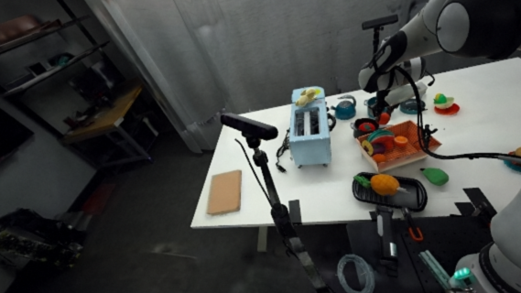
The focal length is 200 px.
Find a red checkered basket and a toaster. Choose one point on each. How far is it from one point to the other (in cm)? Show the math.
Red checkered basket: pixel (416, 154), depth ≈ 84.2 cm
Toaster: pixel (311, 145), depth ≈ 94.0 cm
Difference in the image plane ≈ 40.8 cm
Depth difference = 94.0 - 84.2 = 9.8 cm
Straight-line distance = √(difference in the image plane² + depth difference²) = √(40.8² + 9.8²) = 42.0 cm
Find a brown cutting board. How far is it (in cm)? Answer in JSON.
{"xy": [226, 197], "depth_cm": 108.3}
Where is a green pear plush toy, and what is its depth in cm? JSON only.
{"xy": [429, 172], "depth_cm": 81.4}
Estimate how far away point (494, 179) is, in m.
0.77
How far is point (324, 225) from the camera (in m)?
1.59
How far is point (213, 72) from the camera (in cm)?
178.8
